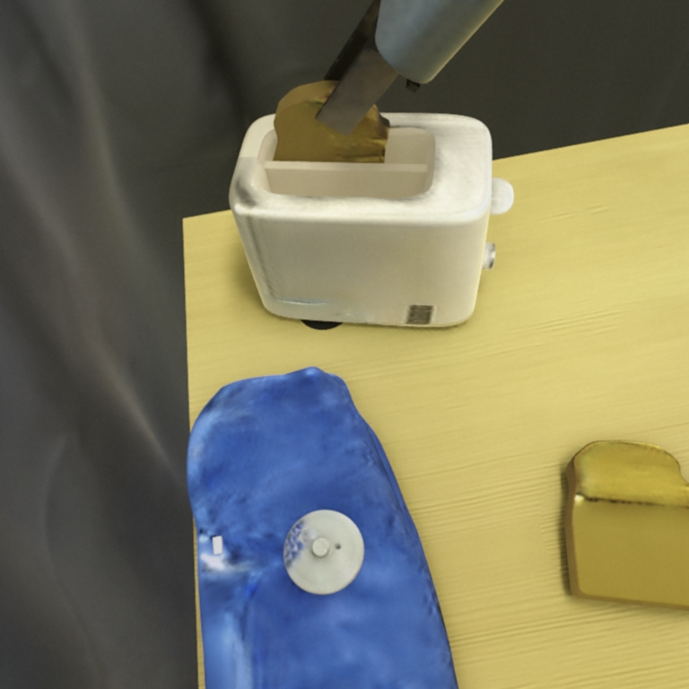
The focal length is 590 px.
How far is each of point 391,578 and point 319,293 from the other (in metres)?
0.260

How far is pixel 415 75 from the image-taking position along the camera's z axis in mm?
355

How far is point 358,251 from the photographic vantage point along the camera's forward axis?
19.64 inches

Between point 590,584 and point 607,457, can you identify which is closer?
point 590,584

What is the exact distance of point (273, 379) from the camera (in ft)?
1.756

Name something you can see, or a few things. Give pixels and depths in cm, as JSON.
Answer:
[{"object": "brown toast slice", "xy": [611, 512], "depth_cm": 46.5}, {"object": "white teapot lid", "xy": [323, 565], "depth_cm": 44.3}, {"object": "white toaster", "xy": [421, 253], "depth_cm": 49.1}]

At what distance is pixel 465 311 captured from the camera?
57.1 centimetres

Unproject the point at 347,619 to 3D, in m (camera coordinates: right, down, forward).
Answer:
(0.002, 0.209, 0.444)

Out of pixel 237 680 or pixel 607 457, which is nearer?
pixel 237 680

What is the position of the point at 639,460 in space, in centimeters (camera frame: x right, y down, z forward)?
(24.3, 9.6, 48.3)

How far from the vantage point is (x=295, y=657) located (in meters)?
0.428

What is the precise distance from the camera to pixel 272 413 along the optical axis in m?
0.516

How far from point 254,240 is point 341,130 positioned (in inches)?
4.69

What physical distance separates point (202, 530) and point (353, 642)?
148 millimetres

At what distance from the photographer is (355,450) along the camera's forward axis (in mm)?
501

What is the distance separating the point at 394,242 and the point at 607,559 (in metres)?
0.298

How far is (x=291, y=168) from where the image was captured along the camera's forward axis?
1.664 feet
